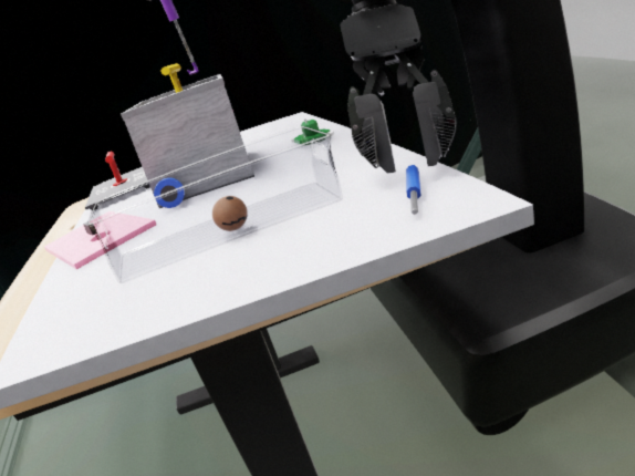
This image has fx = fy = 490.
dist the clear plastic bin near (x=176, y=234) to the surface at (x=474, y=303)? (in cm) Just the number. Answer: 55.3
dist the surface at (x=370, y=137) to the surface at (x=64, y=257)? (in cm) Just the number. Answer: 41.0
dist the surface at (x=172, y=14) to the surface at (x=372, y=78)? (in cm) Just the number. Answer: 35.1
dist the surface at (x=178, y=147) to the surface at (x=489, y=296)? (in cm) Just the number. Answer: 56.6
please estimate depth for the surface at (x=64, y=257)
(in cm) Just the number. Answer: 58.4
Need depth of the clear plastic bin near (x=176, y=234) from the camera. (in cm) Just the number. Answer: 46.5
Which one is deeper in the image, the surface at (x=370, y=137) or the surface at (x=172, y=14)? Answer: surface at (x=172, y=14)
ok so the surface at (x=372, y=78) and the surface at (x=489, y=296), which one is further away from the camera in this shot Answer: surface at (x=489, y=296)
